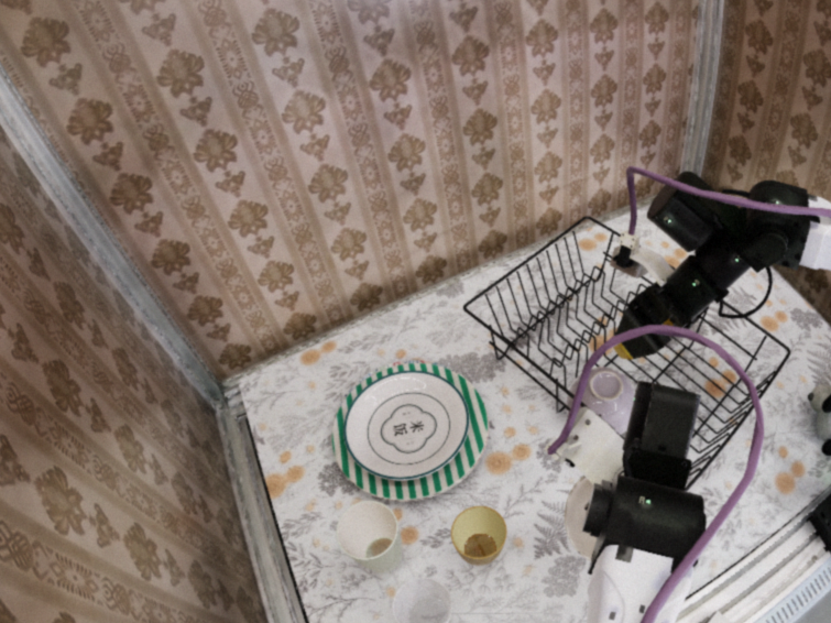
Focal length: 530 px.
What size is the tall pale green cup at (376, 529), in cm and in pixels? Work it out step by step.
True size ≈ 8.0 cm
Edge pixels: (354, 560), (391, 510)
Size in the image = √((391 − 354)² + (560 − 510)²) = 62 px
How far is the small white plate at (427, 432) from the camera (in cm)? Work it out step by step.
True size ≈ 19.9 cm
Edge pixels: (343, 425), (468, 425)
Size in the image = 468 − 343 = 125 px
Distance from the camera = focal length × true size ÷ size in the image = 530 × 19.9 ÷ 125 = 84.4 cm
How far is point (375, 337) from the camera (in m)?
0.994
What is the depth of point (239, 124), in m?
0.692
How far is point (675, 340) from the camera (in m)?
0.820
